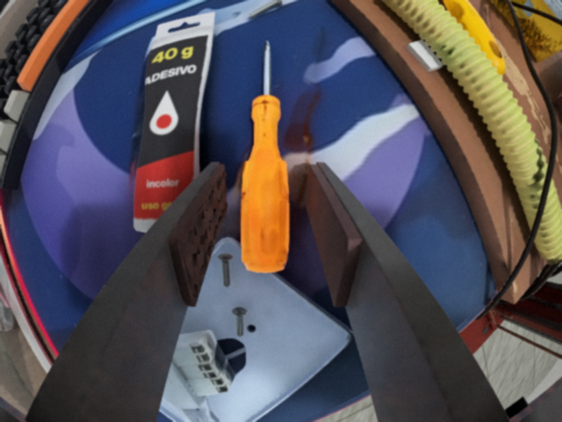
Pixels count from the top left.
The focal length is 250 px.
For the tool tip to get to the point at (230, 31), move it 2.2 centimeters to the left, 7.7 centimeters up and 5.8 centimeters forward.
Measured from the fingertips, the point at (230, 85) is 6.0 centimeters away.
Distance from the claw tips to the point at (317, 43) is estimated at 8.8 centimeters.
